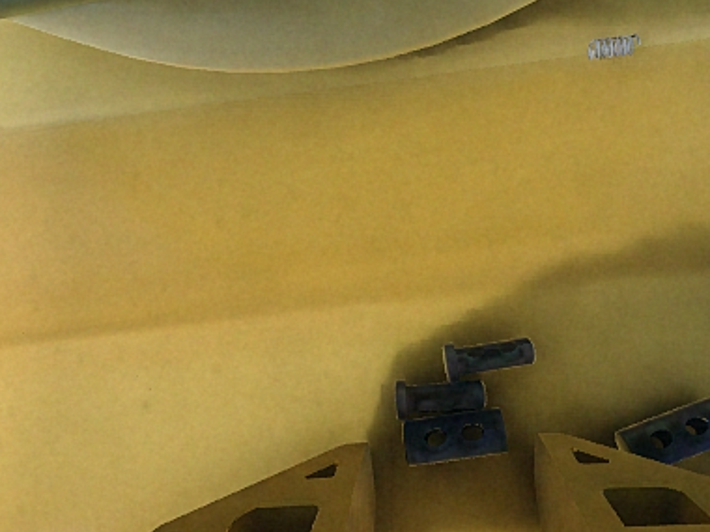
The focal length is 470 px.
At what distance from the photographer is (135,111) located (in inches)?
4.35

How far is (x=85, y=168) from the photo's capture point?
111 mm

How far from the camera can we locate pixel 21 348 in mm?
109

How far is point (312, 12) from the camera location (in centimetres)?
6.1

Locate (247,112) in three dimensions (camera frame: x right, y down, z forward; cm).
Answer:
(-2.2, -3.4, 10.6)

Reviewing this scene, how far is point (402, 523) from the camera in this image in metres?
0.092

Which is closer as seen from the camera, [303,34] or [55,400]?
[303,34]

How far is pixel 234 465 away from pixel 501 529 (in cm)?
5.3

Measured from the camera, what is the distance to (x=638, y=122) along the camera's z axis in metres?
0.090

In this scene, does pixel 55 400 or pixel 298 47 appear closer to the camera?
pixel 298 47

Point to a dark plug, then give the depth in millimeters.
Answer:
(447, 400), 86 millimeters

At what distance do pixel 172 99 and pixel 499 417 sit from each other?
0.313 feet

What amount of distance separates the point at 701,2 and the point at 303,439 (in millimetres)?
123

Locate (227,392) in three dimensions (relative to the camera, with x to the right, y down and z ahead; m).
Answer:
(-0.025, 0.025, 0.100)

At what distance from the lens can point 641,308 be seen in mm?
87

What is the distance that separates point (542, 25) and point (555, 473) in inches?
3.47

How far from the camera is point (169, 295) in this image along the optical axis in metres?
0.105
